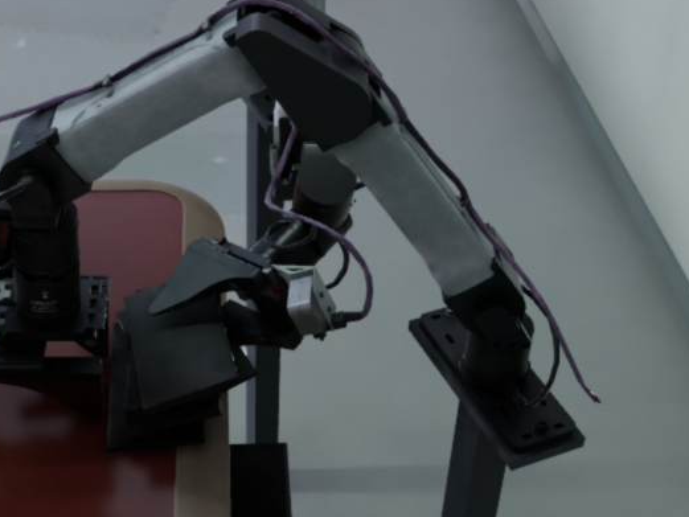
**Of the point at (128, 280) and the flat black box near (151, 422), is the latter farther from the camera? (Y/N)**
N

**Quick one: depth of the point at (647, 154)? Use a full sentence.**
By my estimate, the point at (647, 154) is 272cm from the camera.

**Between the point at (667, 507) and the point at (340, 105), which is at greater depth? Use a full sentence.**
Looking at the point at (667, 507) and the point at (340, 105), the one further back is the point at (667, 507).

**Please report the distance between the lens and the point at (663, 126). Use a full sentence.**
In camera coordinates, the point at (663, 126) has a depth of 262cm.

